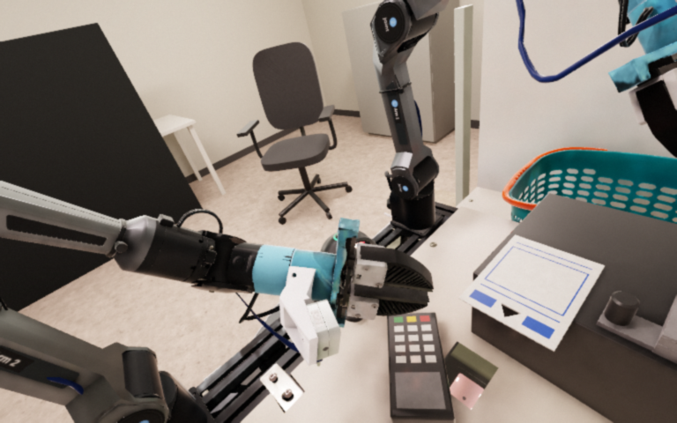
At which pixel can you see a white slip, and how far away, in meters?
[522, 283], 0.358 meters

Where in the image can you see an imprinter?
(623,306)

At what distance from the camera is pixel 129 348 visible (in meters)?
0.379

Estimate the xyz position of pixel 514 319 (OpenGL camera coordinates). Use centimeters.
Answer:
(18.7, -11.5, -32.4)

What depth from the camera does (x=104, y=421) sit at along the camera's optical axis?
301 mm

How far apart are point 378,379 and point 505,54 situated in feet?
2.615

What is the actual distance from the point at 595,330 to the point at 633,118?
60.7 centimetres

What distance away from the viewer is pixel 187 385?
1379 mm

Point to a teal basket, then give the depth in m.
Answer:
(618, 166), 0.653 m

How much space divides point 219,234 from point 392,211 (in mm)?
440

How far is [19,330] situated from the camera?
271 mm

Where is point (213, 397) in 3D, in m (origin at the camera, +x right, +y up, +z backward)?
(-0.193, -0.289, -0.472)

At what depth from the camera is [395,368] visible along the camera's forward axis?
414 millimetres

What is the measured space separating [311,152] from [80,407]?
1.857 metres

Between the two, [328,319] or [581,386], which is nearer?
[328,319]

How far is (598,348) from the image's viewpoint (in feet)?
0.998

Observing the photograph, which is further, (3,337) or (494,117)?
(494,117)

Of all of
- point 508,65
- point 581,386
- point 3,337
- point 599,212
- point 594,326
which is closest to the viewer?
point 3,337

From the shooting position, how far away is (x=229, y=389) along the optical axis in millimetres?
489

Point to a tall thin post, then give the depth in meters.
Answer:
(461,125), 1.238 meters

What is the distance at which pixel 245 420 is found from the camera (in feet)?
1.402
